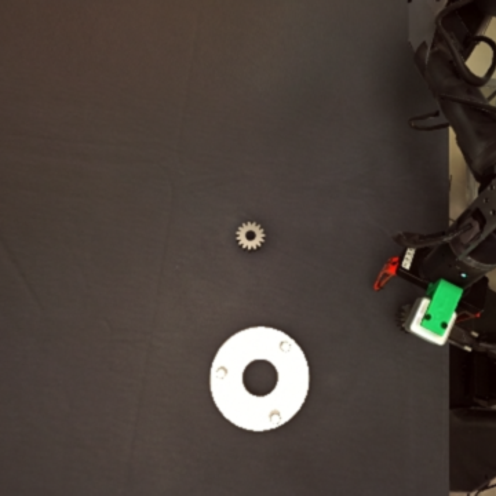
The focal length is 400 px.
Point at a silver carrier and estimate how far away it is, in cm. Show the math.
Location: (294, 378)
Opposite edges: (259, 327), (259, 429)
Size in pixels = 429 - 327 = 102 px
Real size ≈ 13.6 cm
Distance = focal length * real size / size in pixels = 400 * 13.6 / 102 = 53.3 cm
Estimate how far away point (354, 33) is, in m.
0.70
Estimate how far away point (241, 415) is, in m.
0.54
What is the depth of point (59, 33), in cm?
65.1
